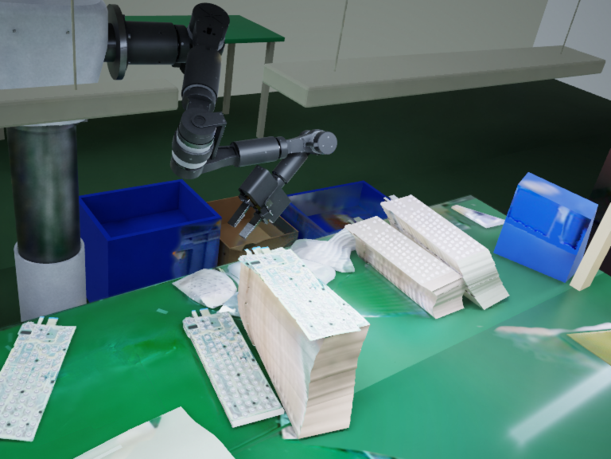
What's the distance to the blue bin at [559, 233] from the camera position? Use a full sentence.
Along the camera's viewing axis, the blue bin at [559, 233] is 6.6 feet out.
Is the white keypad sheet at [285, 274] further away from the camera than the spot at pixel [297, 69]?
Yes
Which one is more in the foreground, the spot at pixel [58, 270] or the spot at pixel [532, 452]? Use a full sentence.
Between the spot at pixel [58, 270] and the spot at pixel [532, 452], the one closer to the camera is the spot at pixel [532, 452].
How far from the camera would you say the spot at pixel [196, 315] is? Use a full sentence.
The spot at pixel [196, 315] lies at roughly 5.3 feet from the camera.
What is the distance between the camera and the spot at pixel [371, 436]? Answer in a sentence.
The distance from the camera to the spot at pixel [371, 436] comes out to 4.5 feet.
